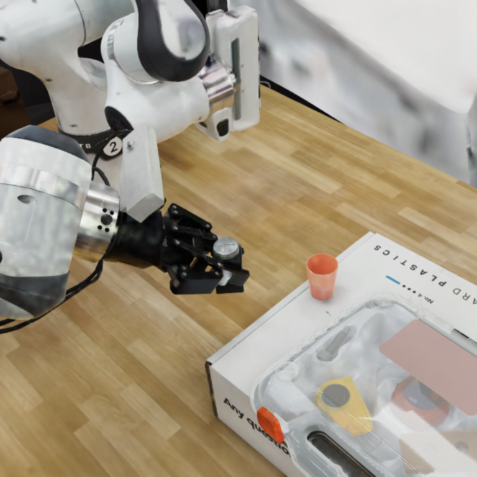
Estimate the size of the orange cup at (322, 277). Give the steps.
Real size ~ 6.1 cm
Endpoints: (322, 253), (322, 300)
Size in the image = 300 - 253 = 47 px
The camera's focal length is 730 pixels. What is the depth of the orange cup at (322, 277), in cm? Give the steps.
Distance from the camera = focal length * real size / size in the image = 730 * 6.1 / 47 = 94.7 cm
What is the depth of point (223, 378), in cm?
88.0
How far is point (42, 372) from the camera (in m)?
1.047
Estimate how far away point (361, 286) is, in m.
0.970
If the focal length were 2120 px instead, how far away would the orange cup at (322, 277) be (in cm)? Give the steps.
Distance from the camera = focal length * real size / size in the image = 2120 * 6.1 / 47 = 275.1 cm
